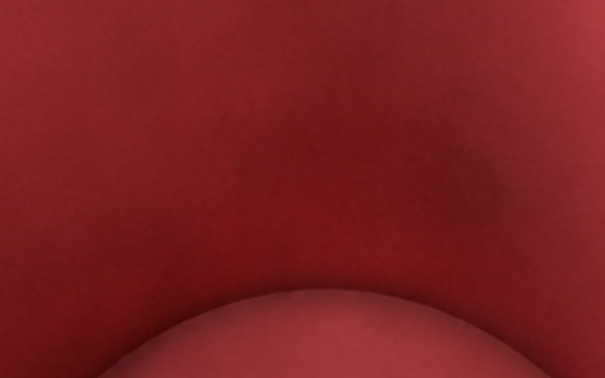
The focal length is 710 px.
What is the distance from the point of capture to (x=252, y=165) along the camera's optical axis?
0.329 feet

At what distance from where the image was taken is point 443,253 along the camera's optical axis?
11.0 cm

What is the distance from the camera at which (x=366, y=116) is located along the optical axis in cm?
9.6

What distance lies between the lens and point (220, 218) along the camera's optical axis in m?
0.105

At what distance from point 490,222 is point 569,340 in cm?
2.1

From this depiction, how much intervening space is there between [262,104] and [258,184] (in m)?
0.014

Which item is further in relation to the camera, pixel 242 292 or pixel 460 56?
pixel 242 292

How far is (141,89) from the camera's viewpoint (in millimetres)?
85

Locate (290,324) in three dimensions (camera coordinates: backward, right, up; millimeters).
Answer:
(-117, -2, -22)

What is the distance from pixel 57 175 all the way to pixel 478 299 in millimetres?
66

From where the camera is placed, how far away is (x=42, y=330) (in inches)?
3.73

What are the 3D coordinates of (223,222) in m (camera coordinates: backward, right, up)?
(-0.106, -0.012, -0.005)

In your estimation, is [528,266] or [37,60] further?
[528,266]

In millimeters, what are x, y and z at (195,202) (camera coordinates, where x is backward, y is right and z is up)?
(-101, -15, -2)

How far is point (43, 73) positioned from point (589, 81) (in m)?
0.062

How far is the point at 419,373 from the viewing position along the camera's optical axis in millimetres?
111

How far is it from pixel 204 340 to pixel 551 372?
0.177 ft

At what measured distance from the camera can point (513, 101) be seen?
0.089 metres

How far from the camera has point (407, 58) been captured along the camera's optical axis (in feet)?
0.294

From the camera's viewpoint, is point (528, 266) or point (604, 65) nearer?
point (604, 65)

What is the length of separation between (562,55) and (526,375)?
5.3cm
